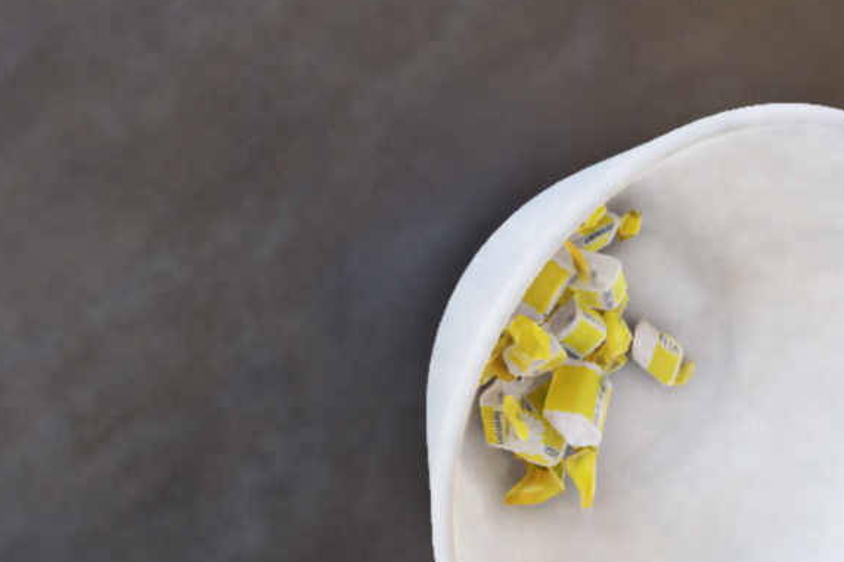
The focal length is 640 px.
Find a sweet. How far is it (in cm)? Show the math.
Pixel: (537, 449)
Endpoints: (523, 457), (550, 422)
Size in pixels = √((550 - 523)² + (457 - 422)²) = 44 px
Real size ≈ 1.3 cm
Depth = focal length × real size / size in pixels = 640 × 1.3 / 44 = 18.9 cm
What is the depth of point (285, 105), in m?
0.175
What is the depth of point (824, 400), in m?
0.208
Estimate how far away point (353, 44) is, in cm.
17.7
